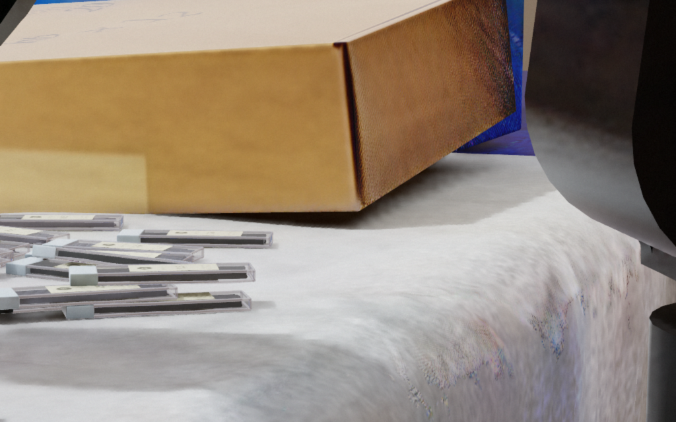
Q: Depth ordering question: the pale capped clear case at pixel (161, 270) in front of the surface at (539, 60) relative to the camera?
A: no
Q: Depth ordering question: the surface at (142, 1) in front of the surface at (168, 153) relative to the camera?
A: no
Q: What's the depth to the surface at (41, 45), in mm? Write numbers in words.
A: one thousand thirty-five millimetres
Q: Between the surface at (41, 45) and the pale capped clear case at pixel (161, 270), what's the distance, in mm? Write numbers in words.
A: three hundred thirty-five millimetres
Q: Camera distance of the surface at (426, 25), in mm? Write numbers in words.
A: one thousand eight millimetres
